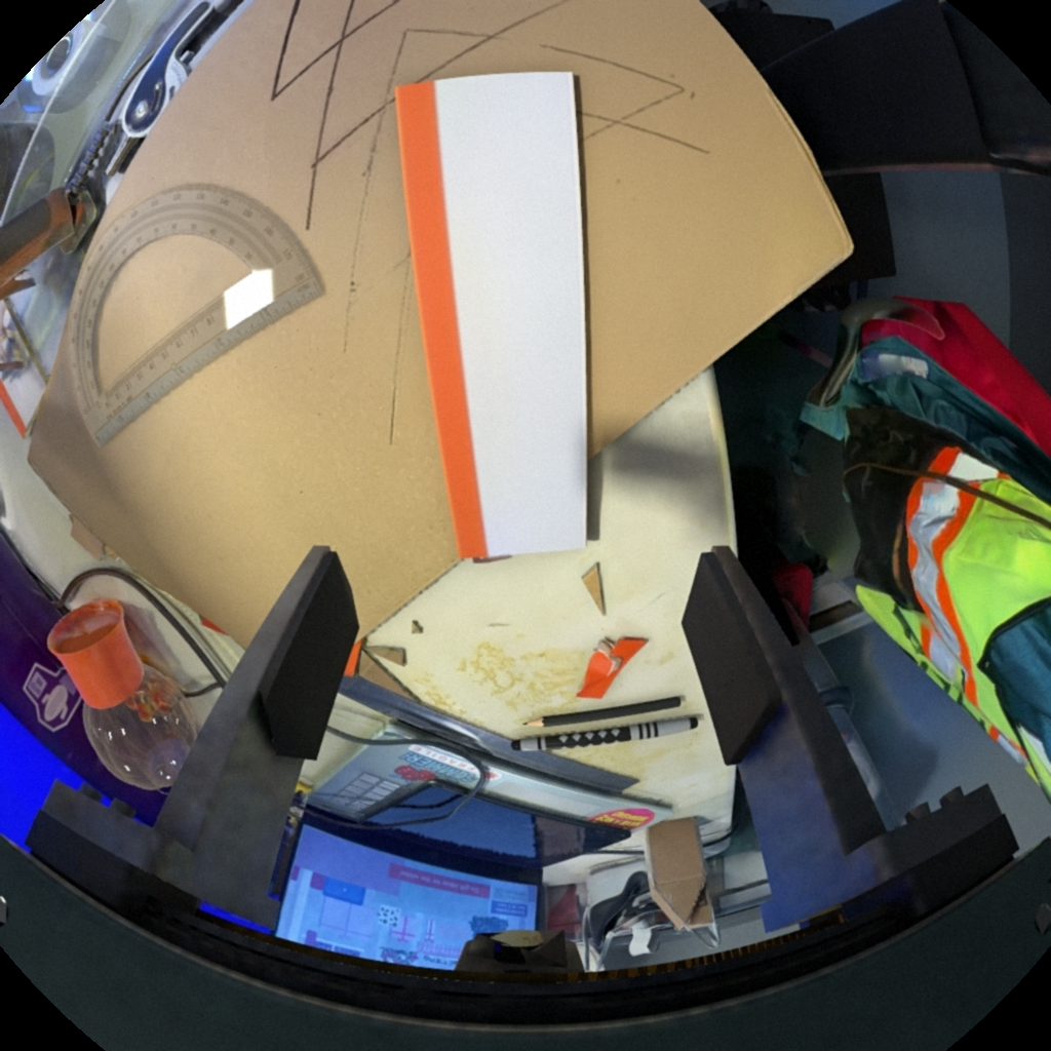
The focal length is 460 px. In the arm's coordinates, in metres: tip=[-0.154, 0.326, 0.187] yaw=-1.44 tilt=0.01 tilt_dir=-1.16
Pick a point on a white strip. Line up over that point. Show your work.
White strip: pixel (465, 249)
Spot straight below the gripper: (519, 436)
Error right in the picture ≈ -0.018 m
Error up in the picture ≈ 0.071 m
Picture right, in the arm's axes = (cos(yaw), sin(yaw)) = (cos(-1.44), sin(-1.44)) = (0.130, -0.991)
Picture up, in the arm's axes = (-sin(yaw), cos(yaw)) = (0.991, 0.130)
Move = error right · picture right + error up · picture up = -0.018 · (0.130, -0.991) + 0.071 · (0.991, 0.130) = (0.068, 0.027) m
Goal = tip + move = (-0.154, 0.326) + (0.068, 0.027) = (-0.086, 0.353) m
Distance to move = √(0.068² + 0.027²) = 0.073 m
Lined up already (within 0.02 m)? 0.073 ≥ 0.02, so no
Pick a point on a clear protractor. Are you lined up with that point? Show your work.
Clear protractor: pixel (284, 271)
Spot straight below the gripper: (519, 436)
Error right in the picture ≈ -0.085 m
Error up in the picture ≈ 0.072 m
Picture right, in the arm's axes = (cos(yaw), sin(yaw)) = (cos(-1.44), sin(-1.44)) = (0.130, -0.991)
Picture up, in the arm's axes = (-sin(yaw), cos(yaw)) = (0.991, 0.130)
Move = error right · picture right + error up · picture up = -0.085 · (0.130, -0.991) + 0.072 · (0.991, 0.130) = (0.060, 0.094) m
Goal = tip + move = (-0.154, 0.326) + (0.060, 0.094) = (-0.094, 0.420) m
Distance to move = √(0.060² + 0.094²) = 0.112 m
Lined up (within 0.02 m)? 0.112 ≥ 0.02, so no
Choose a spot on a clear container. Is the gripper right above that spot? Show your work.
Clear container: pixel (140, 719)
Spot straight below the gripper: (519, 436)
Error right in the picture ≈ -0.279 m
Error up in the picture ≈ -0.178 m
Picture right, in the arm's axes = (cos(yaw), sin(yaw)) = (cos(-1.44), sin(-1.44)) = (0.130, -0.991)
Picture up, in the arm's axes = (-sin(yaw), cos(yaw)) = (0.991, 0.130)
Move = error right · picture right + error up · picture up = -0.279 · (0.130, -0.991) + (-0.178) · (0.991, 0.130) = (-0.213, 0.253) m
Goal = tip + move = (-0.154, 0.326) + (-0.213, 0.253) = (-0.367, 0.579) m
Distance to move = √((-0.213)² + 0.253²) = 0.331 m
Lined up (within 0.02 m)? 0.331 ≥ 0.02, so no
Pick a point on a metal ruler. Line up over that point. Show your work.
Metal ruler: pixel (592, 777)
Spot straight below the gripper: (519, 436)
Error right in the picture ≈ 0.060 m
Error up in the picture ≈ -0.310 m
Picture right, in the arm's axes = (cos(yaw), sin(yaw)) = (cos(-1.44), sin(-1.44)) = (0.130, -0.991)
Picture up, in the arm's axes = (-sin(yaw), cos(yaw)) = (0.991, 0.130)
Move = error right · picture right + error up · picture up = 0.060 · (0.130, -0.991) + (-0.310) · (0.991, 0.130) = (-0.299, -0.100) m
Goal = tip + move = (-0.154, 0.326) + (-0.299, -0.100) = (-0.453, 0.226) m
Distance to move = √((-0.299)² + (-0.100)²) = 0.315 m
Lined up already (within 0.02 m)? 0.315 ≥ 0.02, so no
